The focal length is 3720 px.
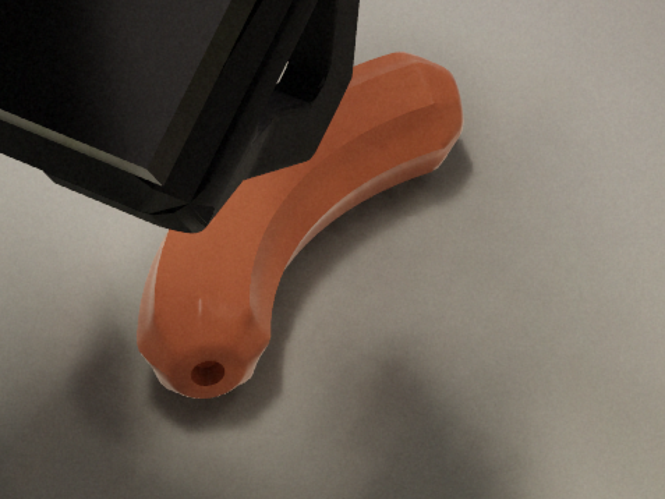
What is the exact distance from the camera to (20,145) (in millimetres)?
427

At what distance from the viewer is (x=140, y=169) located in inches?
15.62

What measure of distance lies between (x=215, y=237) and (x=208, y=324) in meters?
0.016

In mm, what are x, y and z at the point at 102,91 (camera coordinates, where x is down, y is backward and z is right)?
(-17, -399, -25)

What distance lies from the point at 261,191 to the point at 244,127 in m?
0.127

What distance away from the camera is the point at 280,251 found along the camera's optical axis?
553 mm

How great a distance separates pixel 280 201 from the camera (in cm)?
55.3

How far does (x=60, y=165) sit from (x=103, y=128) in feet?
0.094

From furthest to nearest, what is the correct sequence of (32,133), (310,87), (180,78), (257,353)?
(257,353) > (310,87) > (32,133) > (180,78)

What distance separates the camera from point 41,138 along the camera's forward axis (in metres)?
0.423

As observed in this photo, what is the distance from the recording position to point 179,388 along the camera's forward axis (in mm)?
538

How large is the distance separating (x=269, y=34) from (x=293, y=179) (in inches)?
5.23

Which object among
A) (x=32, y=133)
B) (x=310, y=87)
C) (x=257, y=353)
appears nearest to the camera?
(x=32, y=133)

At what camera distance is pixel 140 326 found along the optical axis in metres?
0.543

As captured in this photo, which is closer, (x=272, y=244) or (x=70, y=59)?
(x=70, y=59)

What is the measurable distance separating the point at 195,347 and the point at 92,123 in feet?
0.453

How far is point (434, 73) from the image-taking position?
573 millimetres

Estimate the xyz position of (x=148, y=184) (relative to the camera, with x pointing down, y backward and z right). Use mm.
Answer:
(-7, -414, -21)

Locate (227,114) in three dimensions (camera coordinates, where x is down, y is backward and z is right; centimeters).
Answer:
(-1.5, -42.3, -1.2)

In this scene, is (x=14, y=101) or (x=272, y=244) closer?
(x=14, y=101)

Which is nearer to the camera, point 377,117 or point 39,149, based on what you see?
point 39,149

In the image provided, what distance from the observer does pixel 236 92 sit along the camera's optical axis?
42.2cm

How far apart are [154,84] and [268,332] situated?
0.147 metres
